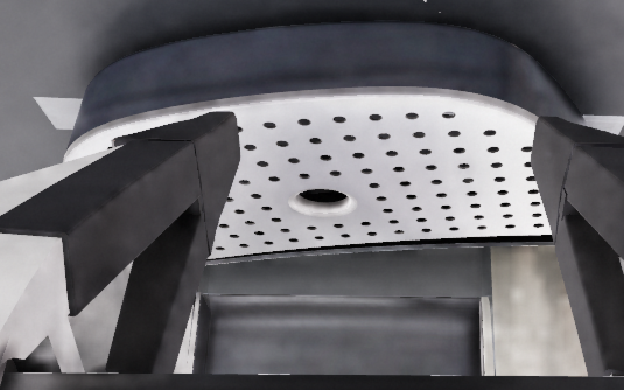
The actual distance between the perforated drip tray located at column 511, row 136 and the point at column 467, row 235 is close to 0.07 m.
The perforated drip tray located at column 511, row 136 lies at roughly 0.21 m from the camera.
Seen from the camera, the point at column 505, row 98 lies at a depth of 0.21 m.
